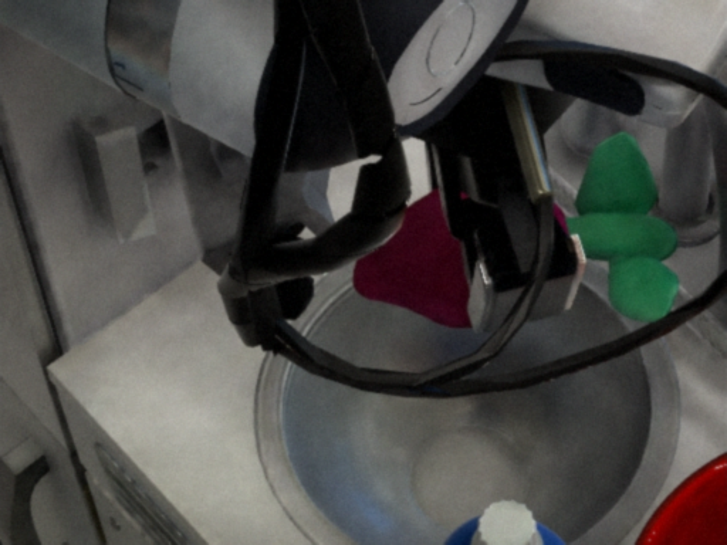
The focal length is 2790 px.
the spot at (117, 334) camera depth (inches) ... 43.8
depth of the pink radish plushie near (616, 200) (inches) ... 39.1
the spot at (411, 20) depth value (inches) ... 26.5
the spot at (597, 128) depth (from camera) (inches) ... 43.6
proximity winner the spot at (582, 426) vs the spot at (230, 46) ... spot at (230, 46)
the spot at (19, 61) camera depth (inches) ... 37.7
depth to the spot at (104, 185) (inches) ... 40.3
